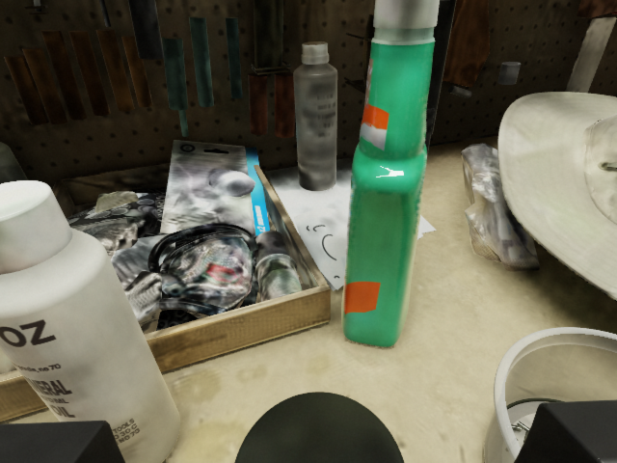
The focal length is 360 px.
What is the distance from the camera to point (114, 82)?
397 millimetres

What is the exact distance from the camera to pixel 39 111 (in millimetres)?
391

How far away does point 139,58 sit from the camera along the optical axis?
39.4 centimetres

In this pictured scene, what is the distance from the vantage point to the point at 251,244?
319mm

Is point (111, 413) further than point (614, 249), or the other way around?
point (614, 249)

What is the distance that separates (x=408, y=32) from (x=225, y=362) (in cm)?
24.4

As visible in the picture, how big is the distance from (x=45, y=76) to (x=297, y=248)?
1.065 ft

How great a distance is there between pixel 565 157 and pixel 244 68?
36.8 cm

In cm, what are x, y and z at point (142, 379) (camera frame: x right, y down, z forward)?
(-8.3, 7.4, 17.9)

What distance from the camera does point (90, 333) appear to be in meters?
0.146

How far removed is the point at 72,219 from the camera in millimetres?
375

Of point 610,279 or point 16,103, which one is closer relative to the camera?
point 610,279

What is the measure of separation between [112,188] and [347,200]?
0.303 m

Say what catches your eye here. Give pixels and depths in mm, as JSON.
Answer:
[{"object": "grey bottle", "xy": [319, 102], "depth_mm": 405}, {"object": "green spray bottle", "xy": [369, 296], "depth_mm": 254}]

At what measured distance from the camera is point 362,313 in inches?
10.28

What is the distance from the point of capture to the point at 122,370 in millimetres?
166

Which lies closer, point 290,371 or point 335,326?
point 290,371

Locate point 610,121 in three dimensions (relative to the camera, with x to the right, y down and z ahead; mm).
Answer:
(301, -110, 358)
